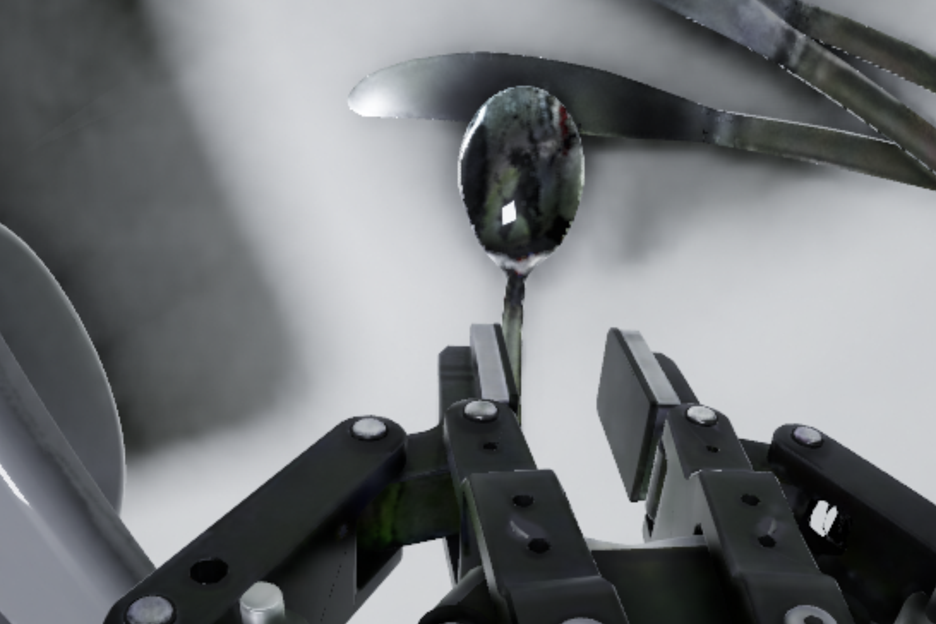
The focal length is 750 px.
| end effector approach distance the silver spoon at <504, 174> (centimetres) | 3.0 |
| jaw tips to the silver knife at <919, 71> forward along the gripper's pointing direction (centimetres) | 3.7 |
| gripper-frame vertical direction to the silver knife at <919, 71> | up |
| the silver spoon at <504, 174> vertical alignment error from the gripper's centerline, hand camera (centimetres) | up 3.9 |
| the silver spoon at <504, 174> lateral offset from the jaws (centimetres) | left 0.8 |
